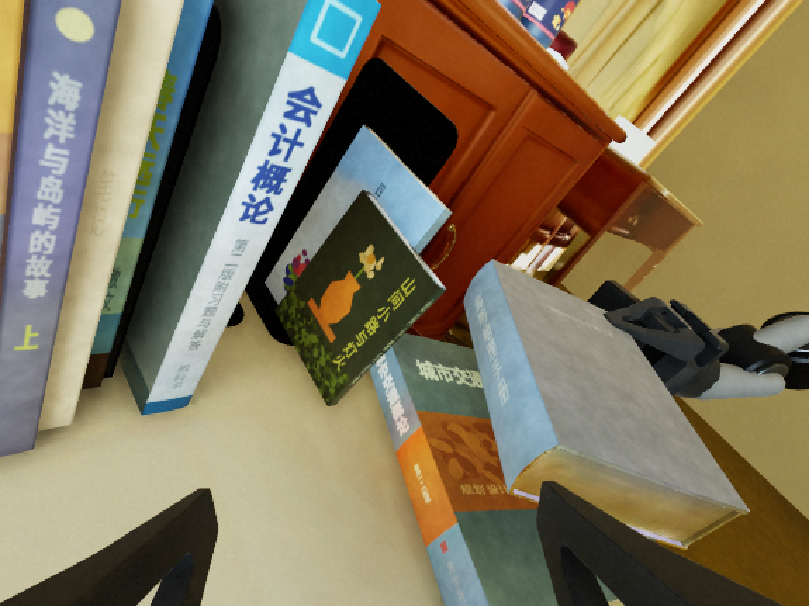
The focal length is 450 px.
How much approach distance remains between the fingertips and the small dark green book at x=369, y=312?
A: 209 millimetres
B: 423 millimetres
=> A
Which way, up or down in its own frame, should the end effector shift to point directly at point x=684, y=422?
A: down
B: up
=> A
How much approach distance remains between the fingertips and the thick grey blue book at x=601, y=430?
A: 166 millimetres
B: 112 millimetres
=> B
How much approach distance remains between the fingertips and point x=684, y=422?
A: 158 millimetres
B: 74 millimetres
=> A
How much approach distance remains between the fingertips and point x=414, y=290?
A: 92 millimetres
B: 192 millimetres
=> B
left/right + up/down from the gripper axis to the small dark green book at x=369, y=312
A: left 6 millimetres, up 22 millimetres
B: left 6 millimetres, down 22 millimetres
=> B
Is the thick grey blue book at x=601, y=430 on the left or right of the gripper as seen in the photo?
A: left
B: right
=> B
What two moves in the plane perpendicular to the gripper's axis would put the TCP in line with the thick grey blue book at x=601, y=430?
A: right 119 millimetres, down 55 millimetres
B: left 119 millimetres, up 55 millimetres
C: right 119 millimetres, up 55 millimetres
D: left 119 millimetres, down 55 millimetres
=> A
